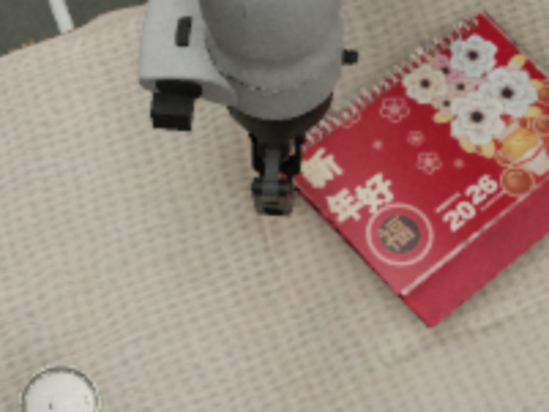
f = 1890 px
The direct distance between the red booklet at 503,124 and the surface at 301,99 works out to 0.28 meters.
The camera sees the red booklet at 503,124 at a depth of 1.43 meters.
The camera is separated from the surface at 479,195 by 1.41 meters.
The z-distance from the camera to the surface at 487,334 is 1.39 meters.
The surface at 301,99 appears at a camera distance of 1.20 meters.
The distance separating the surface at 430,216 and the surface at 88,276 is roughly 0.26 meters.
